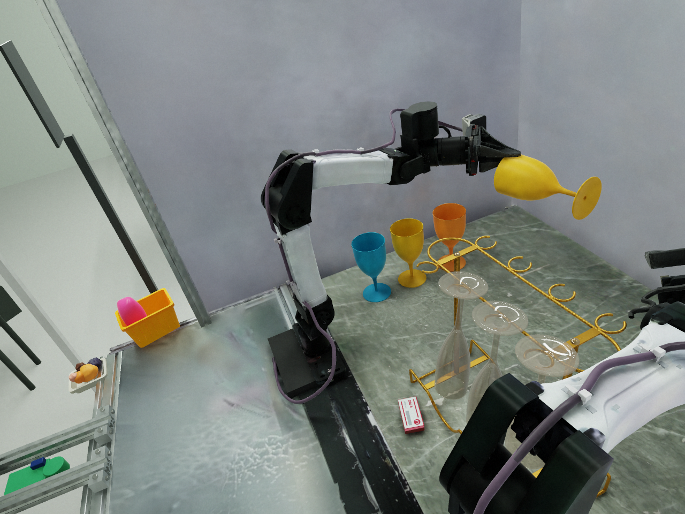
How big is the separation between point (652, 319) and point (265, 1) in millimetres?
881

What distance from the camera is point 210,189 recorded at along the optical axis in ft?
3.564

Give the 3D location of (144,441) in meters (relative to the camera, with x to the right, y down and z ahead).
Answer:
(-0.420, 0.393, 0.961)

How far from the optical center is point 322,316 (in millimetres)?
956

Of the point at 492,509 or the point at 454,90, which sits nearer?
the point at 492,509

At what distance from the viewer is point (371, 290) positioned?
1.202 metres

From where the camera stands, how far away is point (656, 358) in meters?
0.379

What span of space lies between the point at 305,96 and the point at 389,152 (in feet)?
0.923

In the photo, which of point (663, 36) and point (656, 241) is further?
point (656, 241)

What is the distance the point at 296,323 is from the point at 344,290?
18.0 centimetres

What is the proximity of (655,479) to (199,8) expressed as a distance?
45.60 inches

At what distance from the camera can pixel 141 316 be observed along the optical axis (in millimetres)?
1180

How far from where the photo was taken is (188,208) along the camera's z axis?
109.1cm

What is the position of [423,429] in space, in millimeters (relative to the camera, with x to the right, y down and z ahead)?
(152, 327, 856)

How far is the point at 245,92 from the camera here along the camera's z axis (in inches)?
39.23

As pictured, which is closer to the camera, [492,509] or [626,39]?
[492,509]

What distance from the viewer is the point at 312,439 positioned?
885 millimetres
